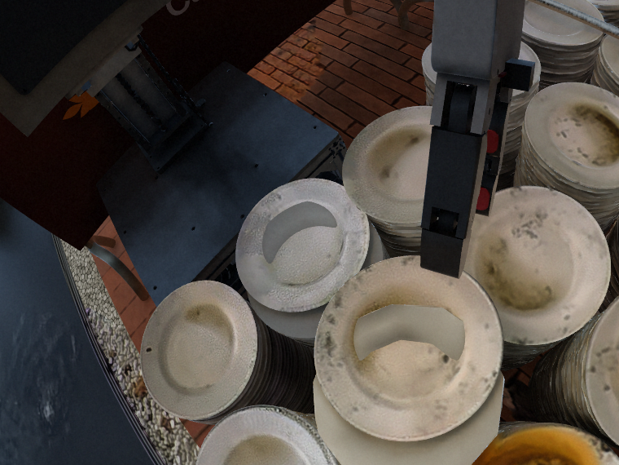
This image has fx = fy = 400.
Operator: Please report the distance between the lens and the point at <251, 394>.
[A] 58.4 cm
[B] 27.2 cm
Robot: [A] 58.4 cm
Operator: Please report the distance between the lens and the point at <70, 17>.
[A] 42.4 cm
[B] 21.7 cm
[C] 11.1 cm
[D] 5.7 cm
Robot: [A] 42.4 cm
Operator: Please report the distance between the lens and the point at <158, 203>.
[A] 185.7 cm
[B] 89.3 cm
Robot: [B] 89.3 cm
